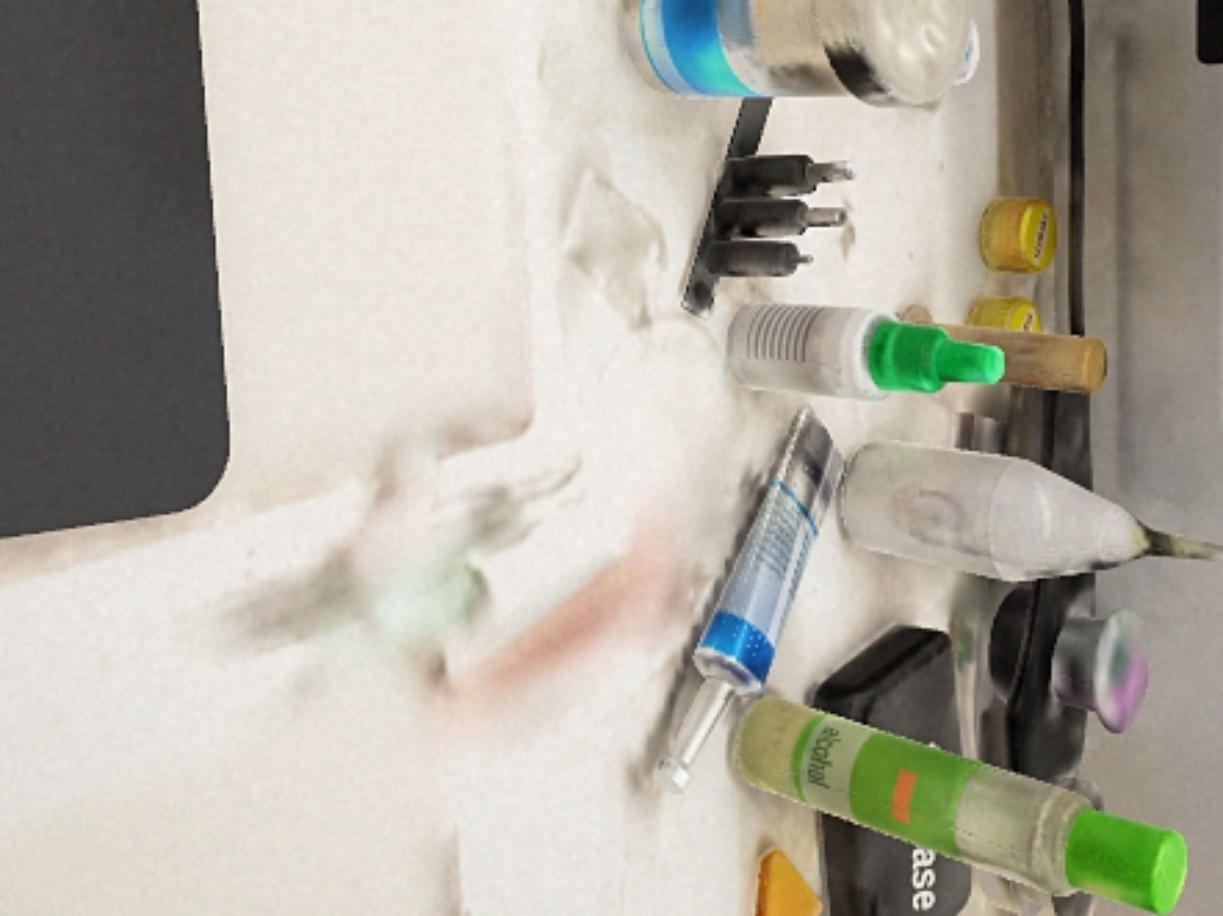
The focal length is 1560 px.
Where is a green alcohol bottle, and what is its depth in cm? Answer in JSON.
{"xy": [1025, 820], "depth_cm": 42.5}
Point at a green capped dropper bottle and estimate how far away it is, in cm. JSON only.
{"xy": [842, 341], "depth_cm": 44.8}
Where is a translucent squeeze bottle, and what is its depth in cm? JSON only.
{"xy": [1058, 516], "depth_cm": 47.4}
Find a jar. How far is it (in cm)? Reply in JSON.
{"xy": [704, 31], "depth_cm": 41.5}
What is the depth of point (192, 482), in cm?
34.3
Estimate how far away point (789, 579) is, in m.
0.48
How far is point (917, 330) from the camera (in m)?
0.44
